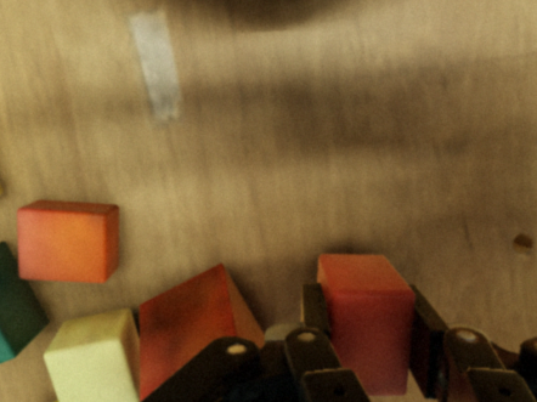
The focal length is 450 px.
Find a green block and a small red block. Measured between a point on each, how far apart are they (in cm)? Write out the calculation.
Green block: at (1, 313), depth ≈ 16.6 cm
Small red block: at (60, 237), depth ≈ 16.8 cm
Difference in the image plane ≈ 3.5 cm
Depth difference = 16.8 - 16.6 = 0.2 cm
Distance = √(difference in the image plane² + depth difference²) = √(3.5² + 0.2²) = 3.5 cm
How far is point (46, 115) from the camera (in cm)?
17.6
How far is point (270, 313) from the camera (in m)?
0.196
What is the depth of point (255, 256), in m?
0.191
